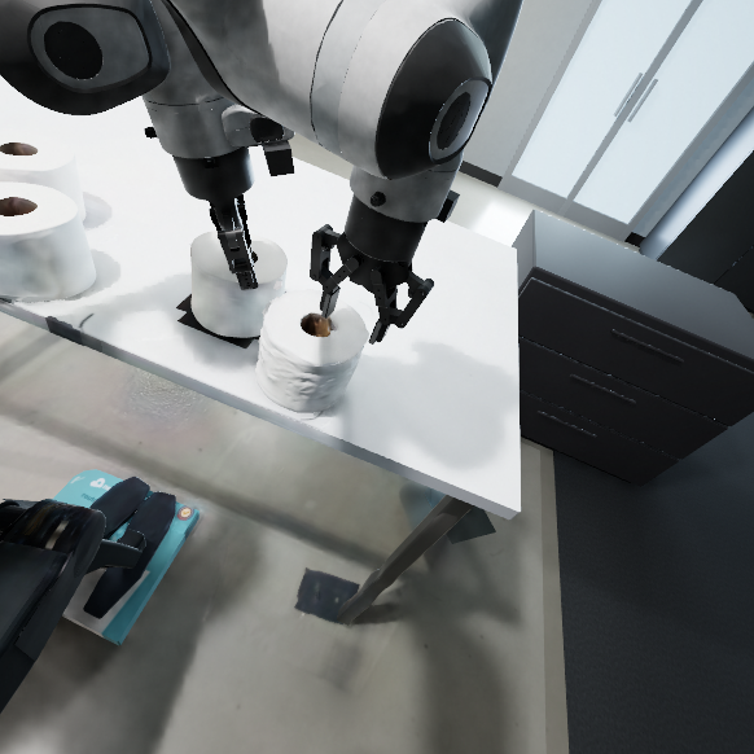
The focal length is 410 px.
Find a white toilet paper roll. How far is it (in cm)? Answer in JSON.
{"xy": [12, 235], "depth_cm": 46.7}
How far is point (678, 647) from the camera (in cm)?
123.5
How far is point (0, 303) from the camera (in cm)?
53.0
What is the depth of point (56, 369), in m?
1.288
